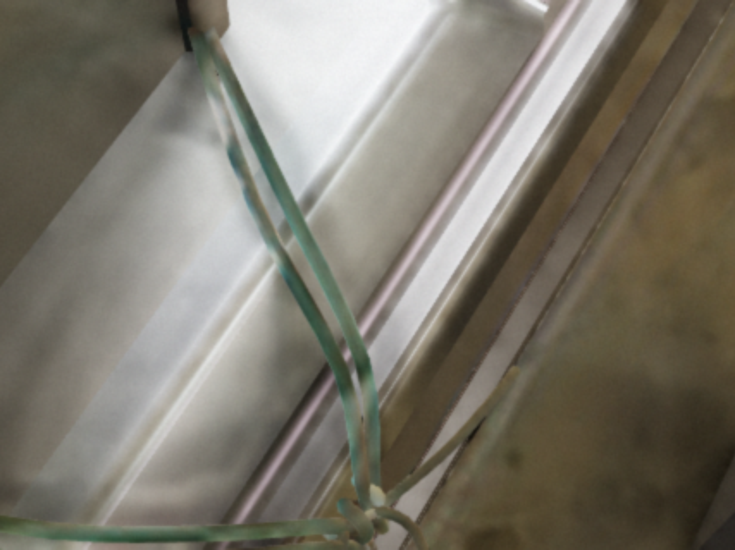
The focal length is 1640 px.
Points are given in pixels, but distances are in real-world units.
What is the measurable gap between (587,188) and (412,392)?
2.404 ft

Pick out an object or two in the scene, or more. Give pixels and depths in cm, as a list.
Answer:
- green cord (362, 530): 33.7 cm

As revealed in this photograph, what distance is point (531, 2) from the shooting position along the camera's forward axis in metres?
0.393

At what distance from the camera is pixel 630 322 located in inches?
47.82

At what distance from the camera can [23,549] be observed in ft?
1.041

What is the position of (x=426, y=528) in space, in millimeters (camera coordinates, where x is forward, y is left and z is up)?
(1154, -41, -179)

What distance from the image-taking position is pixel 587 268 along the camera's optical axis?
48.42 inches

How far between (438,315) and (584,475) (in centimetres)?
83.6

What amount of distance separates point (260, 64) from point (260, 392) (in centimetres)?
7.2

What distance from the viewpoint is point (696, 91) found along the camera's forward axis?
1.287m

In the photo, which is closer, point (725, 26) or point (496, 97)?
point (496, 97)

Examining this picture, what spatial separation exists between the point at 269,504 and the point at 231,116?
8.4cm

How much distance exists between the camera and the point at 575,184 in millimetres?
1255

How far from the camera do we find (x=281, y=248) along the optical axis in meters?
0.339

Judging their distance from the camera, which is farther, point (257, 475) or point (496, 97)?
point (496, 97)

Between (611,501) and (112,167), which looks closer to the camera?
(112,167)

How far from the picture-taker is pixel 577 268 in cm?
123.0

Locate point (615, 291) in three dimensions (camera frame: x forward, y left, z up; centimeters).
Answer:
(122.4, -18.5, -1.2)
